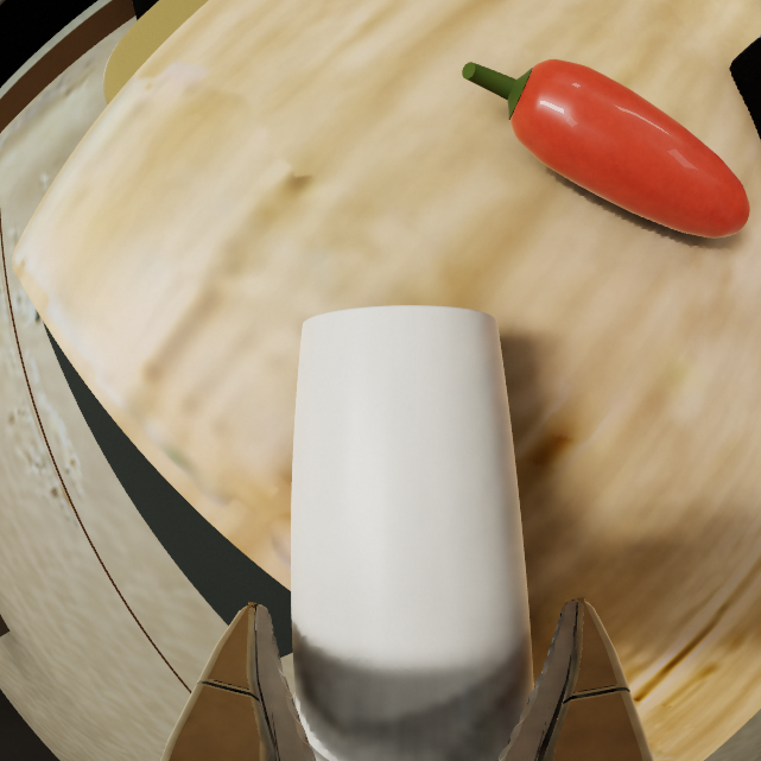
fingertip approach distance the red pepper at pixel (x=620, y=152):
0.012 meters.
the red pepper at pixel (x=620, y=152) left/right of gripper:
Right.
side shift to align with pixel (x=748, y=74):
Right by 0.182 meters.
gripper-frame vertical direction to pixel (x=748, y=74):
Up.
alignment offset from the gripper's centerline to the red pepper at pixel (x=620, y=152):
Right by 0.072 meters, then up by 0.160 meters.
